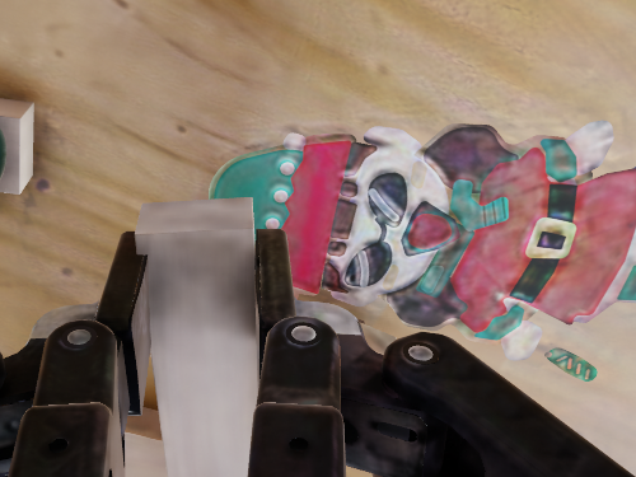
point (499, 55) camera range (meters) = 0.226
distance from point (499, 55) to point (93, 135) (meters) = 0.124
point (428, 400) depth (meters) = 0.118
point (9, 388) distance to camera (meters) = 0.120
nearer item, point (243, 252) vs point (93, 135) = point (243, 252)
